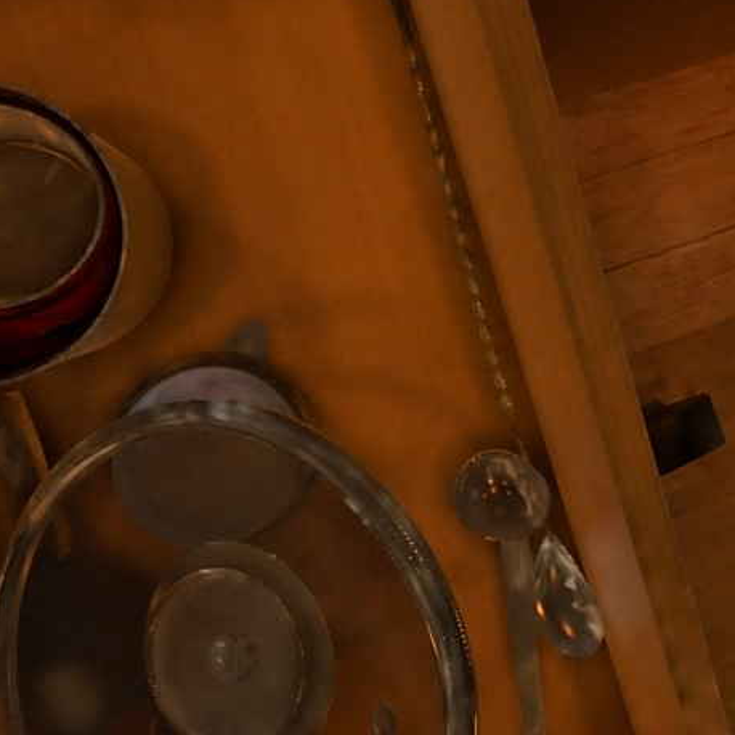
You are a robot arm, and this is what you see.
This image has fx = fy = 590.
Give the depth of the spot at pixel column 272, row 13 relative to the camera. [meters] Return JSON.
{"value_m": 0.211}
Using depth, how far is the measuring spoons at column 487, row 485 from the spot at pixel column 650, row 713 in meters? Return JSON.
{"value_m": 0.102}
The spot at pixel column 580, row 134 and the spot at pixel column 650, row 713: which is further from the camera? Return JSON.
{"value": "spot at pixel column 580, row 134"}
Work out how much farther the spot at pixel column 657, row 366 lies from the camera than the spot at pixel column 291, row 98 does. [meters] Return JSON.
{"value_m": 0.633}
Let me know the depth of the measuring spoons at column 487, row 485. [meters] Return JSON.
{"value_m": 0.247}
How far does the camera sit from the spot at pixel column 125, row 146 in meters? Return JSON.
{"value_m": 0.222}
